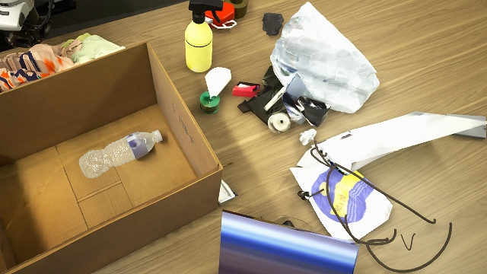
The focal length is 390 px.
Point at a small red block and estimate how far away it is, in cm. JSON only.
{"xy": [241, 91], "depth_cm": 112.7}
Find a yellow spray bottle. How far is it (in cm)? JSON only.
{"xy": [202, 63], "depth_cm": 113.8}
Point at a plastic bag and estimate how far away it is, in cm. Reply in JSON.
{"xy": [313, 38], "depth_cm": 99.2}
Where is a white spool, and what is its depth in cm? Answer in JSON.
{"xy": [281, 121], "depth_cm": 110.0}
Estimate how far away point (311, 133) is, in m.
1.07
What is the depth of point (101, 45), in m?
1.14
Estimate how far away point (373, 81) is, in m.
1.10
